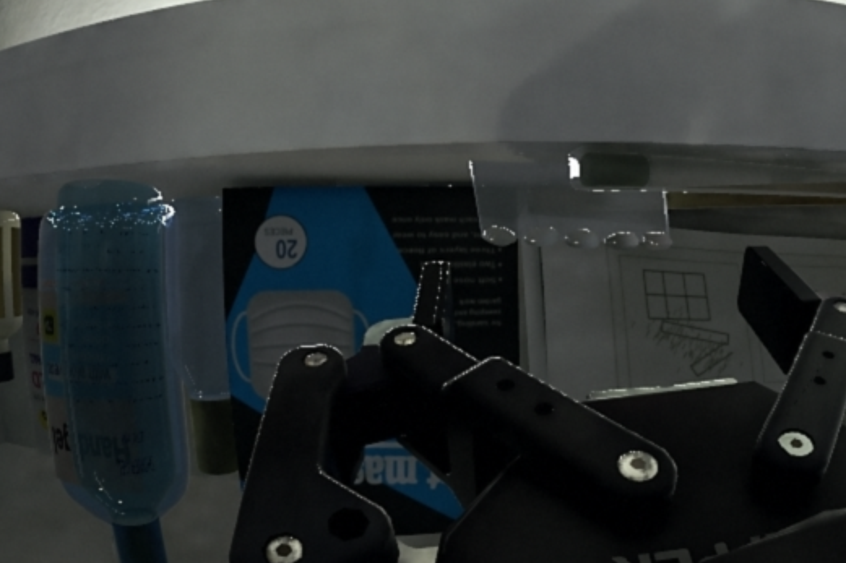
**how much do we translate the arm in the plane normal to the approach direction to target the thermometer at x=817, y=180
Give it in m.**
0.094 meters right / 0.021 meters up

**The thermometer: how far in front of the fingers, along the direction the hand points? Give it in m.**
about 0.028 meters

**Give the along-axis distance from the fingertip plane to the surface at x=403, y=229. Give it in m.**
about 0.069 meters

**Could you tell me the side and height adjustment to line the gripper up with the surface at x=627, y=103? Give it in m.**
0.011 meters right / 0.047 meters up

**How far the fingers are from the surface at x=215, y=12? Give it in m.**
about 0.152 meters

**Work out how far left or right the surface at x=403, y=229 is from the claw. Give it in m.**
0.067 meters left

**How much reach is still needed along the approach axis to get level with the surface at x=627, y=103? Give it in m.**
about 0.015 meters

